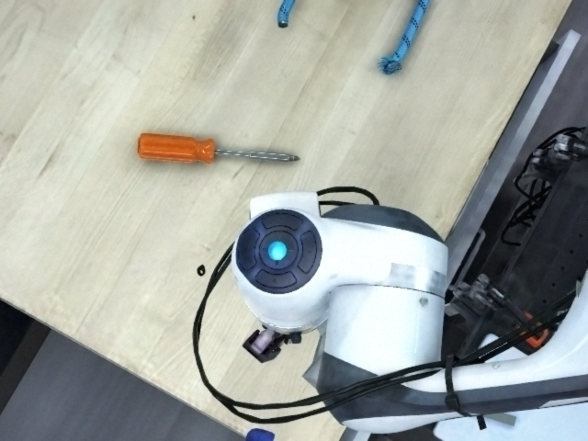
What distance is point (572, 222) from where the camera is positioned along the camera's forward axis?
1619mm

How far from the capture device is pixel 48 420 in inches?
85.95

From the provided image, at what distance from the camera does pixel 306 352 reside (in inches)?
55.37

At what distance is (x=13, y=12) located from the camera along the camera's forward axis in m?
1.425

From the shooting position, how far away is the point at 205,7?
4.784 feet

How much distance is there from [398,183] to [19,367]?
1003 mm

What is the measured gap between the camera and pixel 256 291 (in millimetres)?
967

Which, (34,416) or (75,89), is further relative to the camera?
(34,416)

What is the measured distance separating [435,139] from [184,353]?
395 mm

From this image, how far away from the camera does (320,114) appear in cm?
145.6

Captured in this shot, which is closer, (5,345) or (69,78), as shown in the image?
(69,78)

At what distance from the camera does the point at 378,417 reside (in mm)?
972

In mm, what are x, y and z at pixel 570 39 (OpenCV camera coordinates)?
(424, -278, 1876)

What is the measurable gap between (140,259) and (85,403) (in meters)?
0.871

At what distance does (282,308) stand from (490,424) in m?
0.646

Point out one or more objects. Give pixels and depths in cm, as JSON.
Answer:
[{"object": "orange screwdriver", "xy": [166, 148], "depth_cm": 138.9}, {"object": "blue rope", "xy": [388, 66], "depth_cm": 145.7}]

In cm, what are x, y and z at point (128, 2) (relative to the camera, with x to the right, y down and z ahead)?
(-19.6, -25.8, 144.6)

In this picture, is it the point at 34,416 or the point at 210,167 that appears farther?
the point at 34,416
